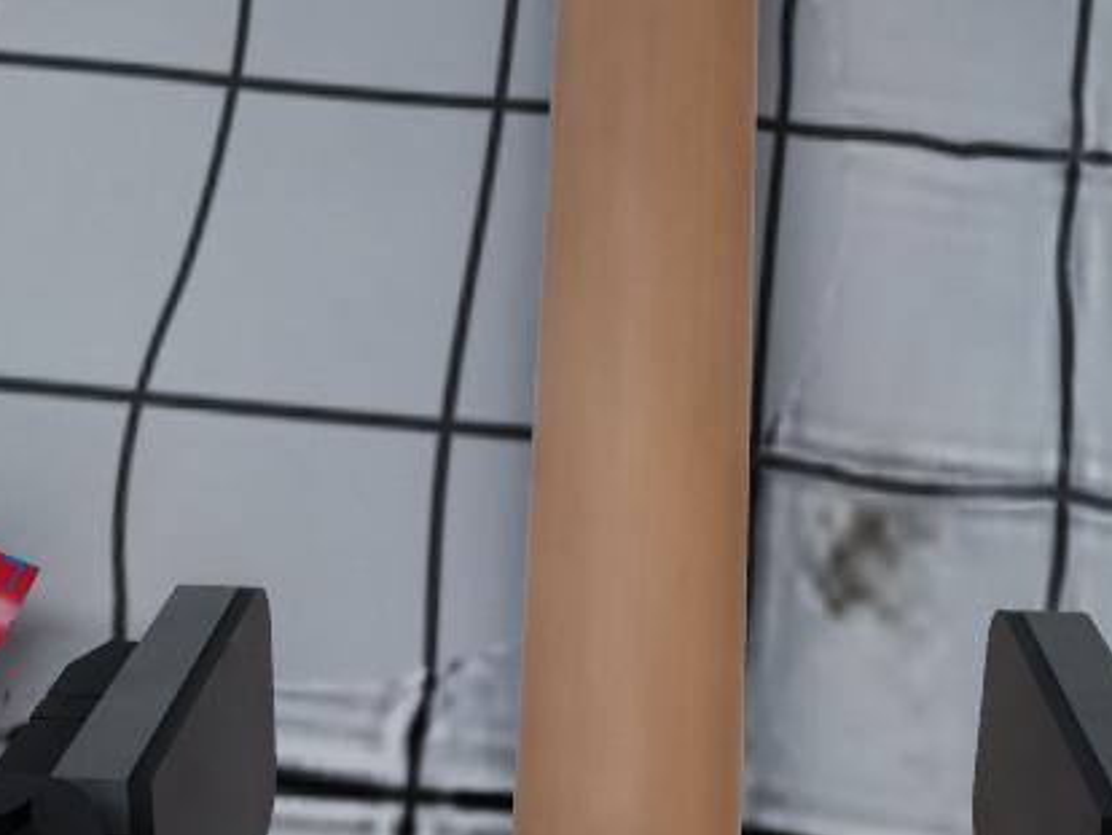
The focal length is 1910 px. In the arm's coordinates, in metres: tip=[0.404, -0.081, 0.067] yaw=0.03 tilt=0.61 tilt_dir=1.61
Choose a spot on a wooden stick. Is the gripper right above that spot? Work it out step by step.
Wooden stick: pixel (659, 506)
Where the gripper would land: (622, 802)
Error right in the image ≈ 0.004 m
Error up in the image ≈ 0.034 m
Image right, in the arm's axes = (cos(yaw), sin(yaw)) = (cos(0.03), sin(0.03)) = (1.000, 0.030)
Image up, in the arm's axes = (-sin(yaw), cos(yaw)) = (-0.030, 1.000)
Move = error right × image right + error up × image up = 0.004 × (1.000, 0.030) + 0.034 × (-0.030, 1.000) = (0.003, 0.034) m
Target = tip + move = (0.404, -0.081) + (0.003, 0.034) = (0.407, -0.047) m
Distance to move = √(0.003² + 0.034²) = 0.034 m
Lined up (within 0.02 m)? 0.034 ≥ 0.02, so no
